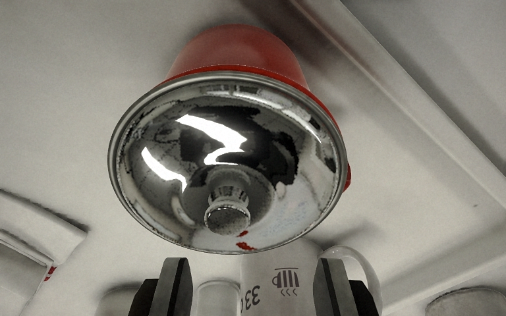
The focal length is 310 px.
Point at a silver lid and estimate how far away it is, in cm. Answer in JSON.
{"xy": [253, 187], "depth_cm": 11.5}
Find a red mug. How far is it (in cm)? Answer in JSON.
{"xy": [249, 45], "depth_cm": 13.6}
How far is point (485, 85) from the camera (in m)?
0.20
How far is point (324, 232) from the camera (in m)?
0.28
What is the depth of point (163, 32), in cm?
16.9
